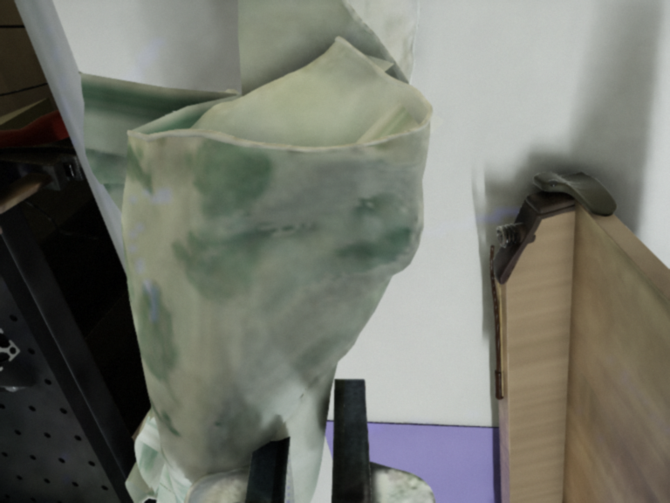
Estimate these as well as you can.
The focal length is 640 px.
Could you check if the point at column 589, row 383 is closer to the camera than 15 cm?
no

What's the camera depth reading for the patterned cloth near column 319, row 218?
Depth: 9.2 cm.

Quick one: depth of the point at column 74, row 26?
It's 34.1 cm away.

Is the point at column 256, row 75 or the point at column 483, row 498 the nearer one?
The closer one is the point at column 256, row 75.

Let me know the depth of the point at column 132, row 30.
Around 33.4 cm.

